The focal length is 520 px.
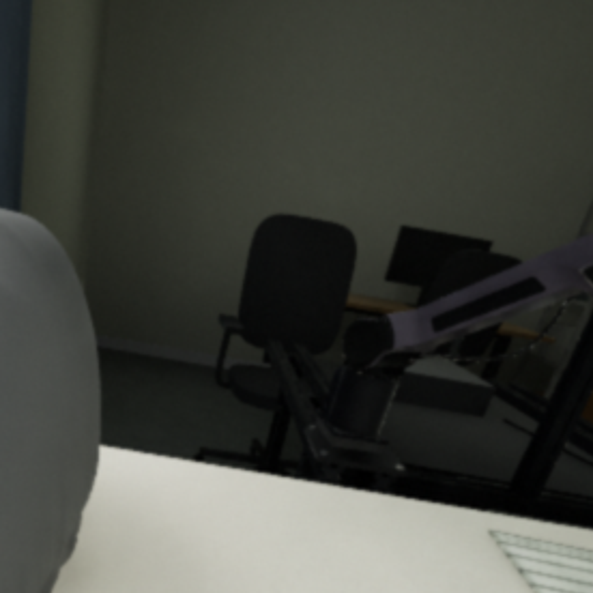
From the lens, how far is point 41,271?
0.989ft

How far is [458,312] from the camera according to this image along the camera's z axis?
2.172 feet

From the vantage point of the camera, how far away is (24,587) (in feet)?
0.75

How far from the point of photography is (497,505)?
83.5 centimetres

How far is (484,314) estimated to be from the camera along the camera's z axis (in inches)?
25.31

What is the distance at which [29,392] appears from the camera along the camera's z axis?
0.858ft

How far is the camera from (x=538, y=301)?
0.62m

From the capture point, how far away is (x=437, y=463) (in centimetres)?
88.1
